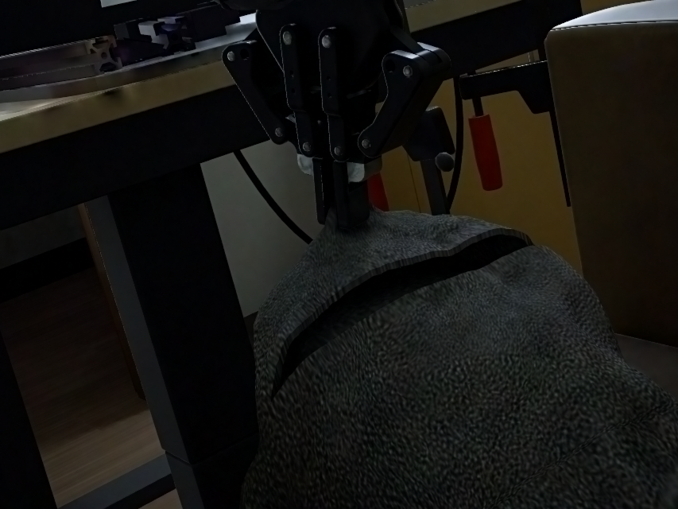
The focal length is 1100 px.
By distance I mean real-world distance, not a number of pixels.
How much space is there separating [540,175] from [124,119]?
134.2 cm

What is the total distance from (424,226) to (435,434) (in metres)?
0.145

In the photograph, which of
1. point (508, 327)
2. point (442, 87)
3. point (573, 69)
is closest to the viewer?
point (508, 327)

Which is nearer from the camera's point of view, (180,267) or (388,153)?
(180,267)

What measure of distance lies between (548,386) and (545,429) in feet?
0.075

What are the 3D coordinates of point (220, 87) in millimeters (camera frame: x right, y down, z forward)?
(-85, -120, 791)

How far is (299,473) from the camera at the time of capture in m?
0.524

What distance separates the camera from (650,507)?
48.1cm

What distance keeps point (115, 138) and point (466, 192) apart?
1479 millimetres

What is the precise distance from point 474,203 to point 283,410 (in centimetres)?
168.7

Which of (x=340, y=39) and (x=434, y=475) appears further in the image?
(x=340, y=39)

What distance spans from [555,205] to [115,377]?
1.058 metres

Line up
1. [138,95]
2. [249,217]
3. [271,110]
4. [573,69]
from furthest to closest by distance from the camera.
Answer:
[249,217] > [573,69] > [138,95] > [271,110]

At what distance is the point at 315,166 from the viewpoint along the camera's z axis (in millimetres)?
578

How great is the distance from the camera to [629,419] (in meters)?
0.511

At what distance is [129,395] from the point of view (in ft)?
7.595

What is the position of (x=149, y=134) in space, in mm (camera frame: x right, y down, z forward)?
(-135, -85, 782)

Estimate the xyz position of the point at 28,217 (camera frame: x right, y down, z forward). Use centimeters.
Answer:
(-20.7, -2.5, 73.7)

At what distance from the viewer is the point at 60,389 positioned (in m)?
2.459

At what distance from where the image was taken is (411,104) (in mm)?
528

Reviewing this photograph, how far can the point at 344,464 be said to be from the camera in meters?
0.505

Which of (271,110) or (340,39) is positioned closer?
(340,39)

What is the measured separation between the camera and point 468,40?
3.103 ft
